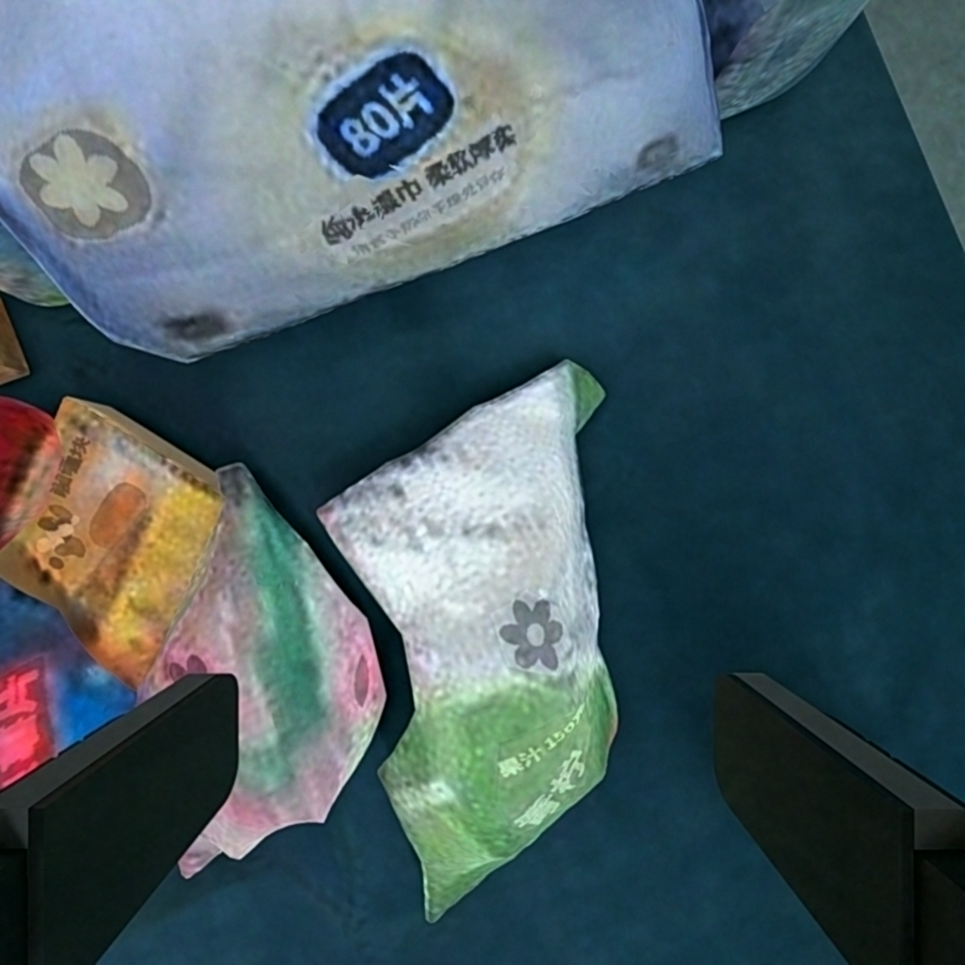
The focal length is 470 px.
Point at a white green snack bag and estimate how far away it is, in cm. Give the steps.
Pixel: (482, 626)
Endpoints: (453, 422), (548, 826)
Apparent size = sqrt((548 - 453)**2 + (826 - 422)**2) = 415 px
Actual size ~ 13.3 cm
Distance from the camera = focal length * actual size / apparent size = 470 * 13.3 / 415 = 15.1 cm
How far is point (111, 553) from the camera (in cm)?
16.5
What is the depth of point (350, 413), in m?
0.189
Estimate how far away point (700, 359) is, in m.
0.192
